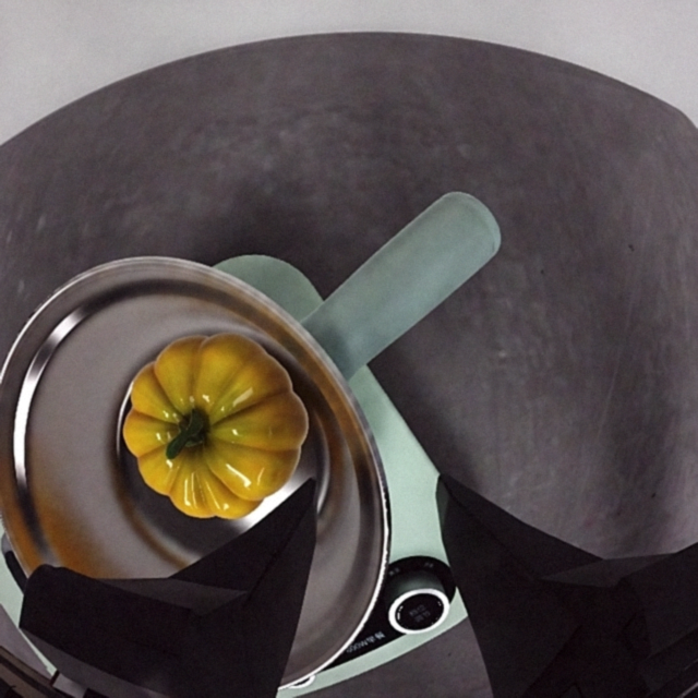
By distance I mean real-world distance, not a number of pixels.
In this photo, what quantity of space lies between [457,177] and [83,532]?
345mm

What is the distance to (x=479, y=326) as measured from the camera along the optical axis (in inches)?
9.25

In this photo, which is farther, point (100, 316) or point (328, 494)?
point (328, 494)

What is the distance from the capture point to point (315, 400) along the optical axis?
6.78 inches

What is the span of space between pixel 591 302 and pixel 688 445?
0.205 meters

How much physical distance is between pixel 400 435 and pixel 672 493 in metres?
0.323

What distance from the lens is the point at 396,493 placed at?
167 mm

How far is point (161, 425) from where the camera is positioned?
116 mm

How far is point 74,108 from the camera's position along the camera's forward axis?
0.860 feet

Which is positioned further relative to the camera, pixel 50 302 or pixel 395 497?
pixel 395 497

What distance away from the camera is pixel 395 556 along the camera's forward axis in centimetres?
16.2

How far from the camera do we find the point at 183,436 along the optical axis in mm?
105

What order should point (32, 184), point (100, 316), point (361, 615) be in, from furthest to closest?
point (32, 184) → point (100, 316) → point (361, 615)

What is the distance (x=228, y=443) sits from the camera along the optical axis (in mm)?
118

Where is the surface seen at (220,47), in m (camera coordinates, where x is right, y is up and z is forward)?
(-0.147, 0.347, 0.271)

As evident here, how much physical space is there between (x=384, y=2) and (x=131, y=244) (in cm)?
35.9

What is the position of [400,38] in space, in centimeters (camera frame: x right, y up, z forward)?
(5.8, 34.8, 27.5)
